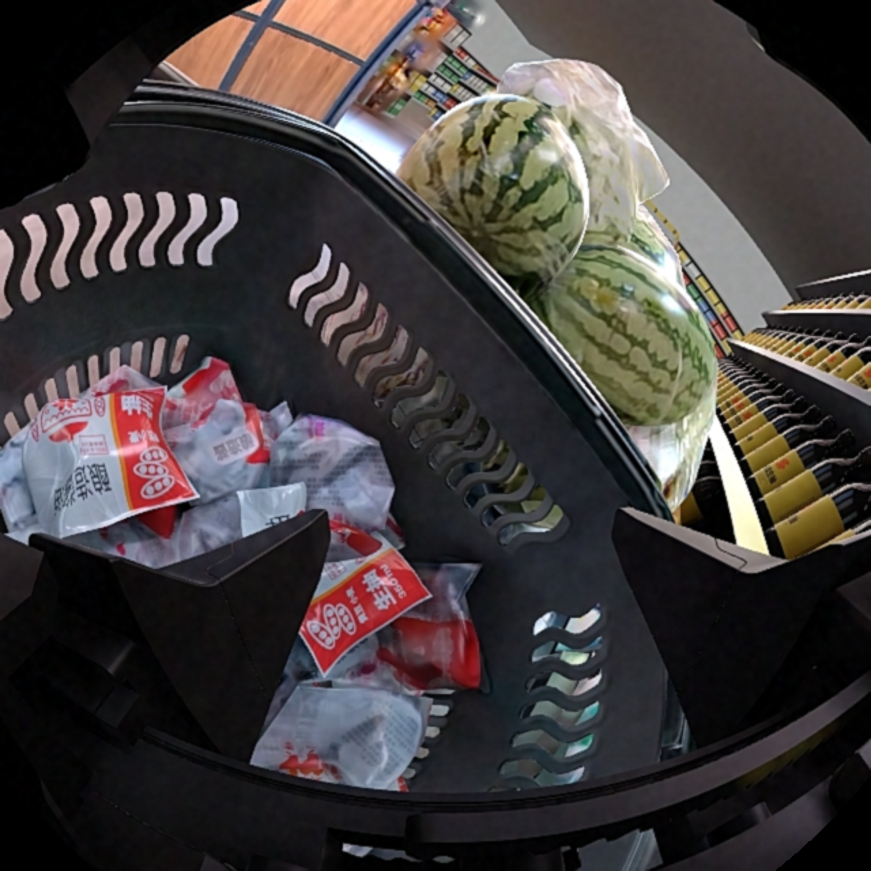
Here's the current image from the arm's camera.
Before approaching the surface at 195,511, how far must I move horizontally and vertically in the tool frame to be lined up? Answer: 7.8 inches left / 2.6 inches down
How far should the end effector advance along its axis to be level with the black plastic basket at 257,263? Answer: 7.5 inches
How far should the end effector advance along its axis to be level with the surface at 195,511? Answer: 4.7 inches
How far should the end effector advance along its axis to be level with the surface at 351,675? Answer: 4.1 inches
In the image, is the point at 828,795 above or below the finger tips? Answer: below
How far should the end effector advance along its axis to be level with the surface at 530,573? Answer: 6.3 inches
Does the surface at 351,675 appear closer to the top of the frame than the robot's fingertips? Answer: no
